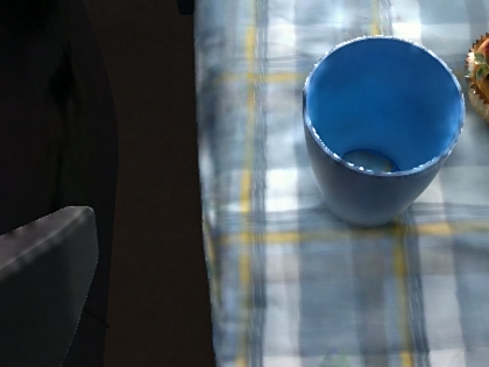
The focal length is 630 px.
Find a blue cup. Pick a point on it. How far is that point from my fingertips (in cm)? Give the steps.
Where the fingertips would meet: at (350, 239), depth ≈ 10.9 cm
Blue cup: at (371, 83), depth ≈ 35.3 cm
Ahead = object depth - fingertip depth = 35.3 - 10.9 = 24.4 cm
Right of the fingertips ≈ 3.4 cm
Down from the fingertips ≈ -3.5 cm
Distance = √(ahead² + right² + down²) = √(24.4² + 3.4² + (-3.5)²) = 24.9 cm
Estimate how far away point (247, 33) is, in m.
0.450
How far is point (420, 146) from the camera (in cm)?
36.5
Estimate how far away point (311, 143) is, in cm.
30.3
